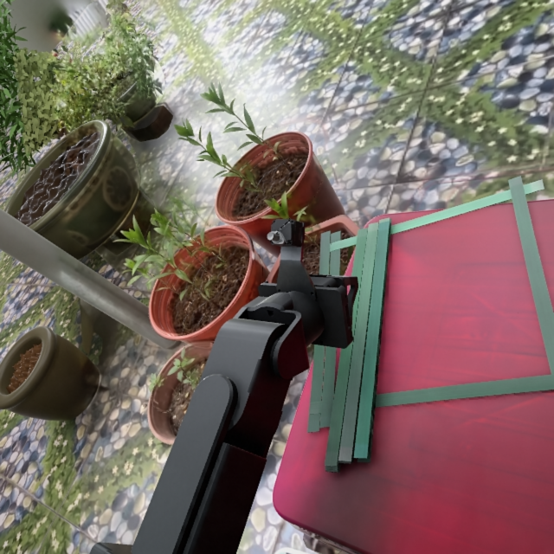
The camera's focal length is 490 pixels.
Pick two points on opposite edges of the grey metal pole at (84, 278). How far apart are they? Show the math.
Actual size ~ 8.9 cm
Edges: (74, 295), (91, 269)
Apparent size = sqrt((91 - 74)**2 + (295 - 269)**2) = 31 px
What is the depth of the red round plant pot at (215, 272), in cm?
139.4
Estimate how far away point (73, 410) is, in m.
1.682
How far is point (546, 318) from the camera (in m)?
0.510
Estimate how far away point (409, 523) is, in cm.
47.9
